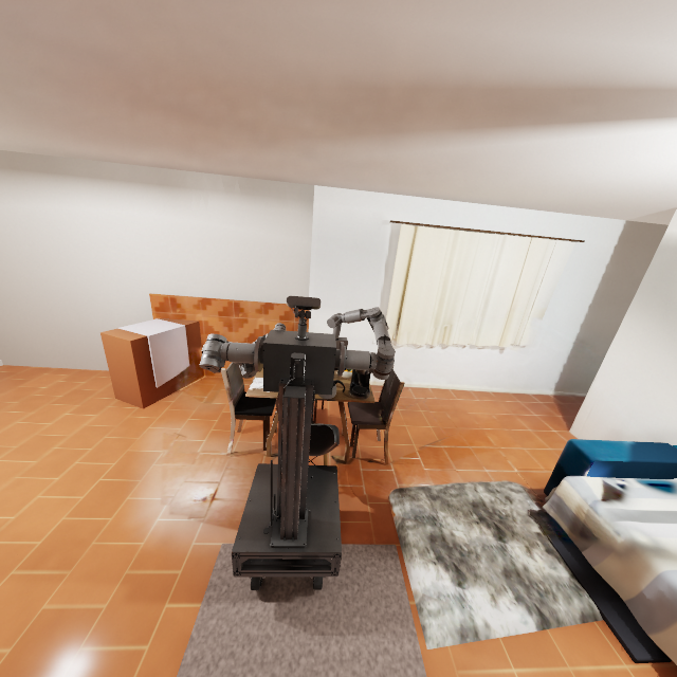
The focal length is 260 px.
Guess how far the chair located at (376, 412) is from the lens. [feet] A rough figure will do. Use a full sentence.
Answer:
Looking through the camera, the chair located at (376, 412) is about 7 feet away.
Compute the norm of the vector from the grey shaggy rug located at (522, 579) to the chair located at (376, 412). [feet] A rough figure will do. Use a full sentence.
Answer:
The direct distance between the grey shaggy rug located at (522, 579) and the chair located at (376, 412) works out to 4 feet.
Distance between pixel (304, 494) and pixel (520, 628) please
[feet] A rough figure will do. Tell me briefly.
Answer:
Between pixel (304, 494) and pixel (520, 628), the distance is 4 feet.
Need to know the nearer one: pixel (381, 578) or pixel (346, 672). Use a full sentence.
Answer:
For pixel (381, 578) versus pixel (346, 672), closer to the camera is pixel (346, 672).
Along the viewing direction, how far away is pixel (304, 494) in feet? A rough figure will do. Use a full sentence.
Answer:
From where the picture was taken, pixel (304, 494) is about 4 feet away.
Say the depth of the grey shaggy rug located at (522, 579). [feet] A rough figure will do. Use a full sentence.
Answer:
Seen from the camera, the grey shaggy rug located at (522, 579) lies at a depth of 5 feet.
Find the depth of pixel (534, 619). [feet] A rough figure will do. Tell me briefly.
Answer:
The camera sees pixel (534, 619) at a depth of 5 feet.
